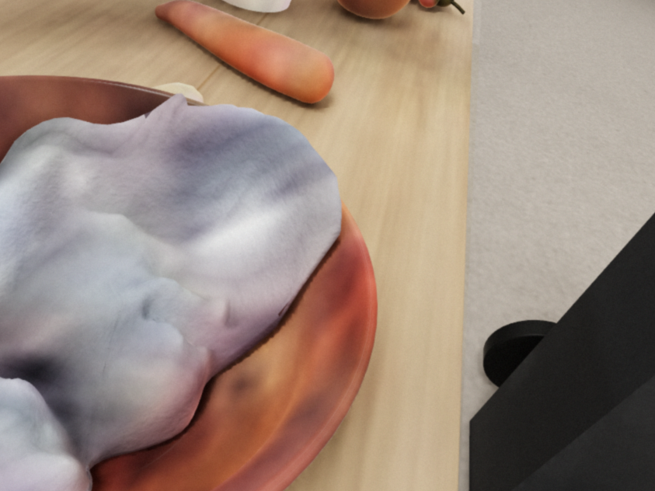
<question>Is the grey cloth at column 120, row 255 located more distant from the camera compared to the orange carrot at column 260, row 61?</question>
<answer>no</answer>
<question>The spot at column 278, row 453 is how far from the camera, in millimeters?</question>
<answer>103 millimeters</answer>
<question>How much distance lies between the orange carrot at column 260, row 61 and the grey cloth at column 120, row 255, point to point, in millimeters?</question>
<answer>173 millimeters</answer>
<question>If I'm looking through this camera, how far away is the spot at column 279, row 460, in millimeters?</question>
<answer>100 millimeters</answer>
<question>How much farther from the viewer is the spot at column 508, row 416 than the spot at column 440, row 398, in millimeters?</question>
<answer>418 millimeters</answer>
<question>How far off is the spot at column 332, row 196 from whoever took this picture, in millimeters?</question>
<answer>141 millimeters</answer>
